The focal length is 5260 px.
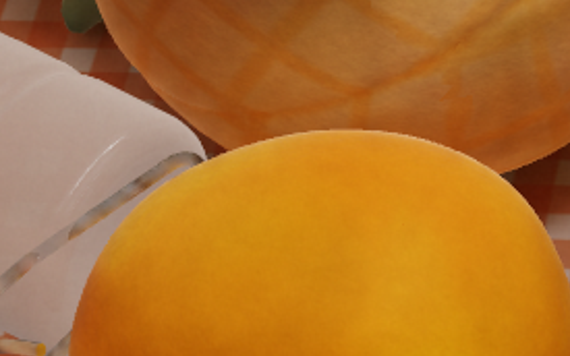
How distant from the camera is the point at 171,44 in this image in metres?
0.667

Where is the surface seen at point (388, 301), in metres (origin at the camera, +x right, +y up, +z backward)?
(0.012, -0.014, -0.585)

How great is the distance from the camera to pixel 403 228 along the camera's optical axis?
1.937 feet

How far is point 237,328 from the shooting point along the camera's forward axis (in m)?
0.584

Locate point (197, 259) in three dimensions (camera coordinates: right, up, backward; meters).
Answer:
(-0.010, -0.009, -0.589)

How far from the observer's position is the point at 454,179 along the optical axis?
60.0 cm

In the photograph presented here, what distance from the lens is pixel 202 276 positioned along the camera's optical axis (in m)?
0.588

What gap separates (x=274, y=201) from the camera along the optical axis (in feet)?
1.942

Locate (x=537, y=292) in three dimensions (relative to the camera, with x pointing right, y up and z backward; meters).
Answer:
(0.029, -0.013, -0.598)

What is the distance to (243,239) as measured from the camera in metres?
0.589

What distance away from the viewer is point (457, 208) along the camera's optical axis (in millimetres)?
596

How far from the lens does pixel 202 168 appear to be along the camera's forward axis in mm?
603
